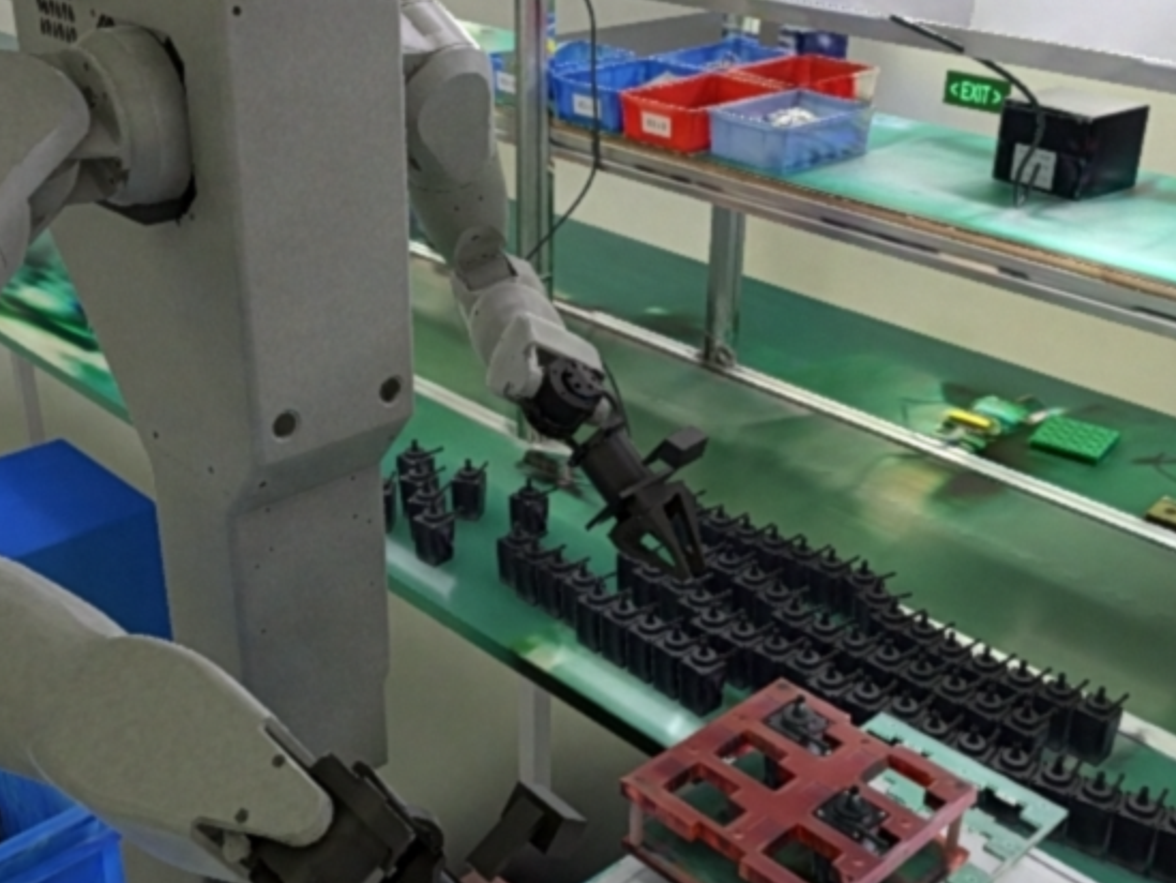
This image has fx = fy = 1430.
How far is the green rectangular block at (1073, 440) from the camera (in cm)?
223.1
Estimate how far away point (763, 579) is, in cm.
179.6
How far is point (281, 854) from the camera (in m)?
0.680
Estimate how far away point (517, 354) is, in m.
1.468
